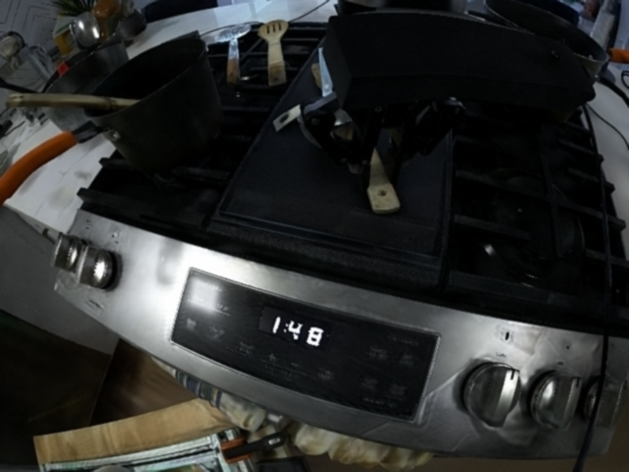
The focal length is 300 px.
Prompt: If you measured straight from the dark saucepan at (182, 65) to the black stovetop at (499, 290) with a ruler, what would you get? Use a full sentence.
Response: The vector from the dark saucepan at (182, 65) to the black stovetop at (499, 290) has a length of 46.9 cm.

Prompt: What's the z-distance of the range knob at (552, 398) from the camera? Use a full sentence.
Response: The distance between the lens and the range knob at (552, 398) is 17.7 cm.

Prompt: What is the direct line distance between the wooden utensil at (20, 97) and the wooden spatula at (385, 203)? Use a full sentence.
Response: Measured in 3D, the distance from the wooden utensil at (20, 97) to the wooden spatula at (385, 203) is 43.6 cm.

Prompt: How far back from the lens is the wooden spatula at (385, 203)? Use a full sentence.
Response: In camera coordinates, the wooden spatula at (385, 203) has a depth of 27.2 cm.

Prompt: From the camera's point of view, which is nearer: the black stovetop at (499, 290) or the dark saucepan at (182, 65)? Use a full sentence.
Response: Of the black stovetop at (499, 290) and the dark saucepan at (182, 65), nearest the camera position is the black stovetop.

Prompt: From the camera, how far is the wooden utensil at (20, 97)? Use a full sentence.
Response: Looking through the camera, the wooden utensil at (20, 97) is about 20.5 cm away.

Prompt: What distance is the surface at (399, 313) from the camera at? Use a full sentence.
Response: The distance from the camera to the surface at (399, 313) is 24.9 cm.

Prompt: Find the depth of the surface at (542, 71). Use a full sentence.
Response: From the lens, the surface at (542, 71) is about 9.6 cm away.

